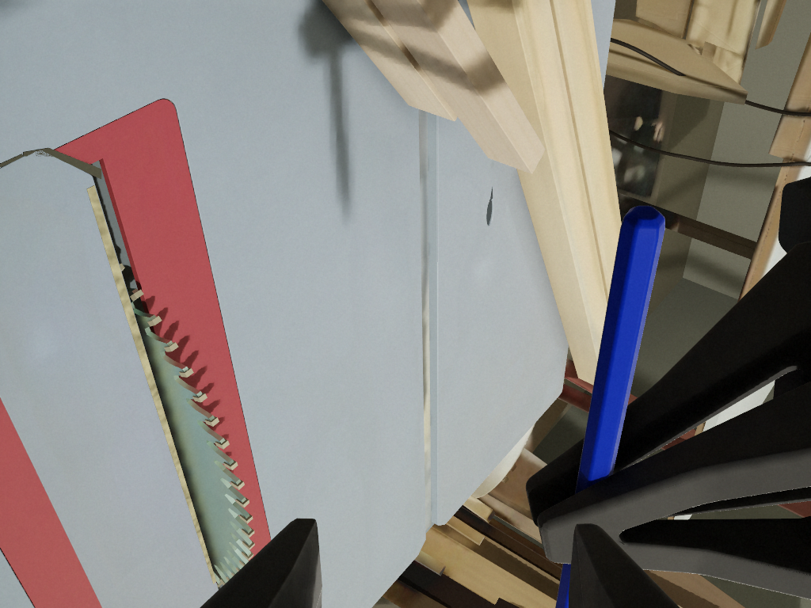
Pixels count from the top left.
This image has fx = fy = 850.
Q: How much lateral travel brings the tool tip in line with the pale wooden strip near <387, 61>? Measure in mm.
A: Left by 24mm
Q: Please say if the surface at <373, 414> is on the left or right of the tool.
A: Left
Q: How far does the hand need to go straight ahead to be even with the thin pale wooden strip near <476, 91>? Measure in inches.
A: About 8.5in
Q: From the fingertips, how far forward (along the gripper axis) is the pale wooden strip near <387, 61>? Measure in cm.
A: About 23.2cm
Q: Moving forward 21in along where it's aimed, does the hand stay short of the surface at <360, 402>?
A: No
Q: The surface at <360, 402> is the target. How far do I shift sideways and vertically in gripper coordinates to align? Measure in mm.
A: Left by 42mm, down by 148mm
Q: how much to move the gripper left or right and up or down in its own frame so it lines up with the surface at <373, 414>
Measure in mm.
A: Left by 36mm, down by 162mm
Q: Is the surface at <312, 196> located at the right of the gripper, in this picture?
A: No
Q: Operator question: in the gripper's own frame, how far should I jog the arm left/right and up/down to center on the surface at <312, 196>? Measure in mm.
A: Left by 53mm, down by 26mm
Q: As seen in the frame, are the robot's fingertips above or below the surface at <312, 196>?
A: Below
